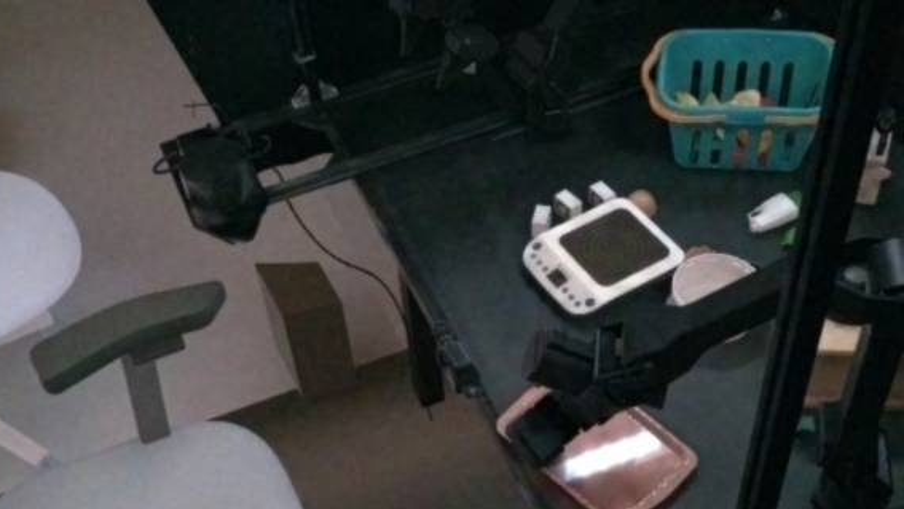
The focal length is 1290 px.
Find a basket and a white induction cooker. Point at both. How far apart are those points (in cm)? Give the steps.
Basket: at (758, 120), depth ≈ 174.7 cm
White induction cooker: at (569, 256), depth ≈ 174.3 cm
Difference in the image plane ≈ 31.5 cm
Depth difference = 174.7 - 174.3 = 0.4 cm
Straight-line distance = √(difference in the image plane² + depth difference²) = √(31.5² + 0.4²) = 31.5 cm
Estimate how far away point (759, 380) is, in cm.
162.4
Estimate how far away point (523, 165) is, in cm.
191.3
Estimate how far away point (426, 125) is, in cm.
199.2
